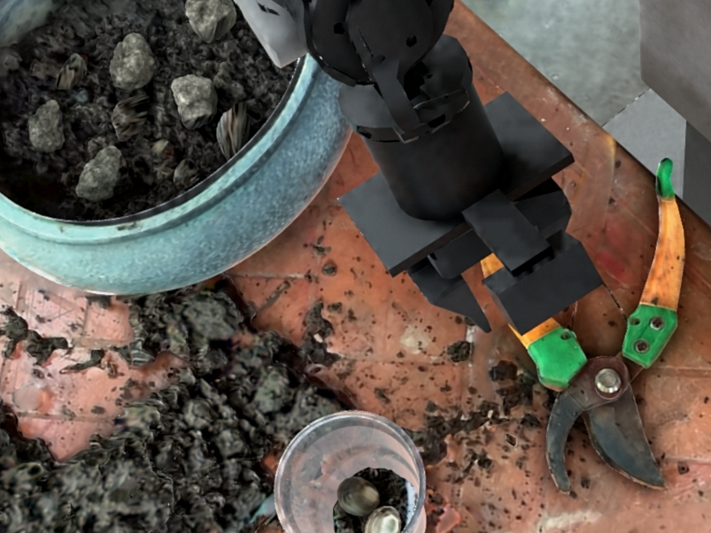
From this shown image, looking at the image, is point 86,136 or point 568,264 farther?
point 86,136

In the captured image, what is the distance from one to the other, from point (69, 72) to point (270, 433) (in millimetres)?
259

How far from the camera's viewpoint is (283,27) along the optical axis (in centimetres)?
49.9

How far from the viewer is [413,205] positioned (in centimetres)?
57.7

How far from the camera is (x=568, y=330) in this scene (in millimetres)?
655

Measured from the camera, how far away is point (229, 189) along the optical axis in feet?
2.135

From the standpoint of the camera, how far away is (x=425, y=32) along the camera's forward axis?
0.497 meters

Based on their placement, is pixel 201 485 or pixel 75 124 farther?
pixel 75 124

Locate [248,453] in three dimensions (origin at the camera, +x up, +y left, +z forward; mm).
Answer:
(-103, 59, 673)

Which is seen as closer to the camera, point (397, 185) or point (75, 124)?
point (397, 185)

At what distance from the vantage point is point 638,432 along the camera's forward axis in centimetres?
63.4

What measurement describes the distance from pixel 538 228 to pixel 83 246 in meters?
0.246

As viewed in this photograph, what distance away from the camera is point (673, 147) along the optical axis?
1.234m

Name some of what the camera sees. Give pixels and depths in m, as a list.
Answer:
- pruning shears (559, 361): 0.649 m

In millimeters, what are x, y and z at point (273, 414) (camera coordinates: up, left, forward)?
(-82, 46, 677)

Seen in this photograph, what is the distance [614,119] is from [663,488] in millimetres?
699

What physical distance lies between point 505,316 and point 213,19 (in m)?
0.299

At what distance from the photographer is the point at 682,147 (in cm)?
123.2
